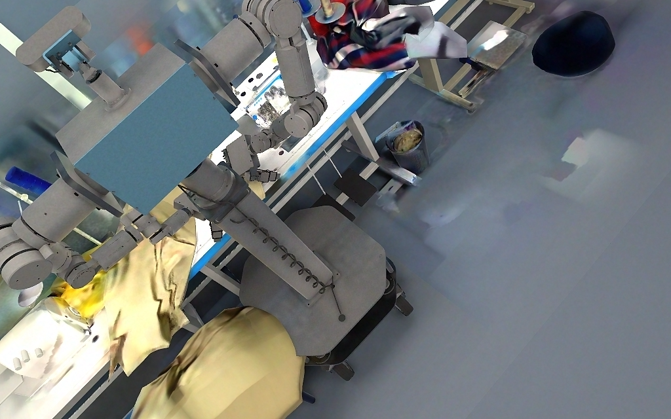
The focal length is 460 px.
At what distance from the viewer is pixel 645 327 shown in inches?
65.84

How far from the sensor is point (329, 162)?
2700 mm

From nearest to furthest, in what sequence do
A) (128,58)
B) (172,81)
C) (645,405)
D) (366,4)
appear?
(172,81) < (645,405) < (128,58) < (366,4)

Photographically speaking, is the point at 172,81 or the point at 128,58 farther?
the point at 128,58

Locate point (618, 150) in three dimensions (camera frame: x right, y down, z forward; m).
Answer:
(1.276, -0.264, 2.055)

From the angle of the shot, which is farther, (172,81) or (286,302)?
(286,302)

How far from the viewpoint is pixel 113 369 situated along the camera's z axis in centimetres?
165.2

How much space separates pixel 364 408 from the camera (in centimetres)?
190.7

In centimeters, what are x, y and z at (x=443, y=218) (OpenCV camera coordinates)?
(52.4, 4.3, 222.0)

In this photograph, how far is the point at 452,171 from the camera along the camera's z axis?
233.8 cm

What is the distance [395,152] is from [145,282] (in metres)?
1.27

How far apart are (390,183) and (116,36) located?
1433 millimetres

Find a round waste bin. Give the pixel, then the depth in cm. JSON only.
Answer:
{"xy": [415, 160], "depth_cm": 230.3}

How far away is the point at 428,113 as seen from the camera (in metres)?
2.60

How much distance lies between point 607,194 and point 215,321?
1.74m

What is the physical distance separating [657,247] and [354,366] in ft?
4.33

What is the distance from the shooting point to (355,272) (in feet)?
5.82

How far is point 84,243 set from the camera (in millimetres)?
1996
